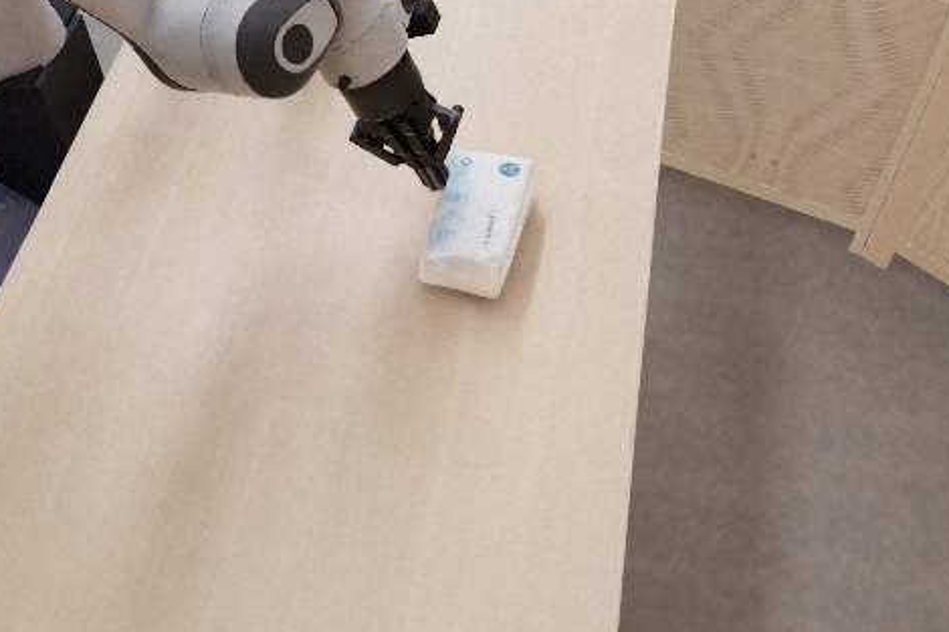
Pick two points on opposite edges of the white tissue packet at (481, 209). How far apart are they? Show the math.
Actual span ≈ 15.2 cm
Opposite edges: (460, 290), (496, 155)
Span in pixels = √((496 − 460)² + (290 − 155)²) = 140 px
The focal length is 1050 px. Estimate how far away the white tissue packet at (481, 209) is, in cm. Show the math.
Depth = focal length × actual span / span in pixels = 1050 × 15.2 / 140 = 114.0 cm
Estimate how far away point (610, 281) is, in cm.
111.4
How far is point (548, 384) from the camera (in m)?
1.05
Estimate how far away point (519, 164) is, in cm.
111.8
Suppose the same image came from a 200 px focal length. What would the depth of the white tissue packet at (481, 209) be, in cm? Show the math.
Depth = focal length × actual span / span in pixels = 200 × 15.2 / 140 = 21.7 cm
